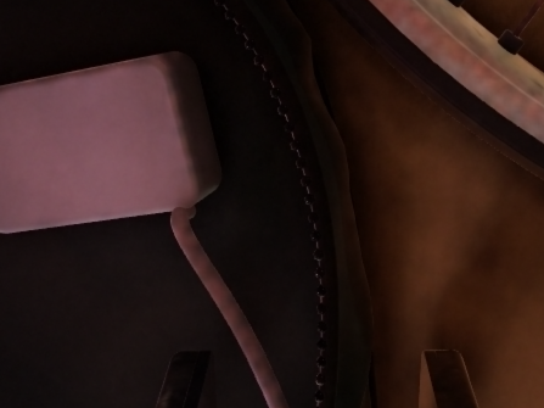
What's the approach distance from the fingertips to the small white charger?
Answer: 0.3 inches
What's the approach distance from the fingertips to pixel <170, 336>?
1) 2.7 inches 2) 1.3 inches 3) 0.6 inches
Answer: 3
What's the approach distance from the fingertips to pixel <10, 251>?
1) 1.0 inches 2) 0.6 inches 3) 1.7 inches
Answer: 1
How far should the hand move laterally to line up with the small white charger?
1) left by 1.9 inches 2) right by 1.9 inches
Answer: 1
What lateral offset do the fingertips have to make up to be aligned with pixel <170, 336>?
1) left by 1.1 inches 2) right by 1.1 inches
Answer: 1
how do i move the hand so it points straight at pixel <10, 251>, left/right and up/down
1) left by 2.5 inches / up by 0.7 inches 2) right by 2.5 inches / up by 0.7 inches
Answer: 1
